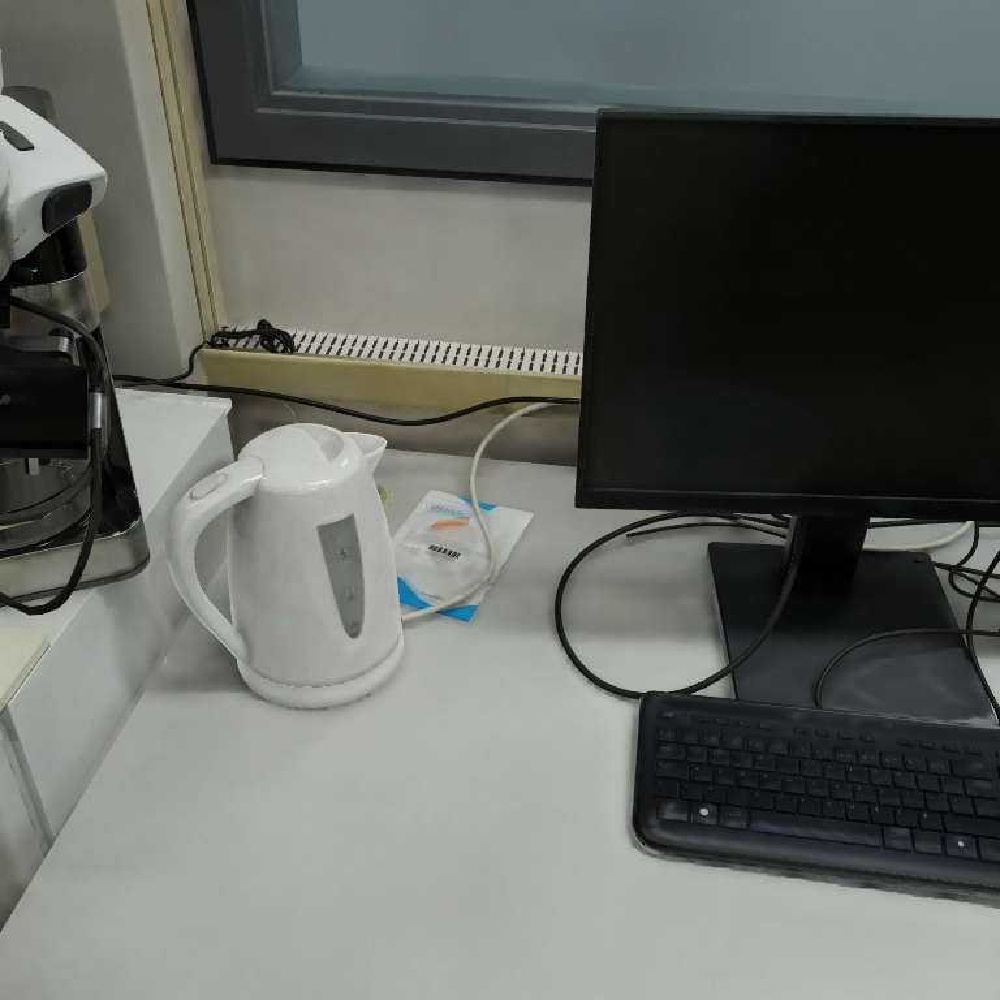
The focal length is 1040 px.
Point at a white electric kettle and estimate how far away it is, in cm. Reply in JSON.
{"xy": [327, 492], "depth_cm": 85.3}
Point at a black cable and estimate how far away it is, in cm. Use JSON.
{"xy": [587, 676], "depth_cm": 98.9}
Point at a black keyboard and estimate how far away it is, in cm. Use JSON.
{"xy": [930, 813], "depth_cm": 84.0}
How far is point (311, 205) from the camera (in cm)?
118.5
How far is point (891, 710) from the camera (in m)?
0.944
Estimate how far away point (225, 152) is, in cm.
115.2
